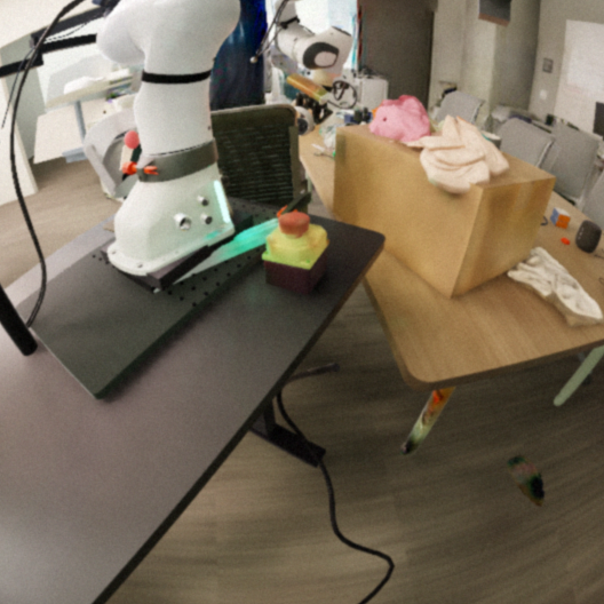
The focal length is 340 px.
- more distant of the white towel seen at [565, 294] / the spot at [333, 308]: The white towel seen at [565, 294]
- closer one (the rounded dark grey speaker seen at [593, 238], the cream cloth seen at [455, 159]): The cream cloth
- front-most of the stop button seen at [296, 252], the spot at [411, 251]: The stop button seen at [296, 252]
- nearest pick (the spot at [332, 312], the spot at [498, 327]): The spot at [332, 312]
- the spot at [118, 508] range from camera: 25.1 cm
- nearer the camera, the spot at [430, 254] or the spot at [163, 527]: The spot at [163, 527]
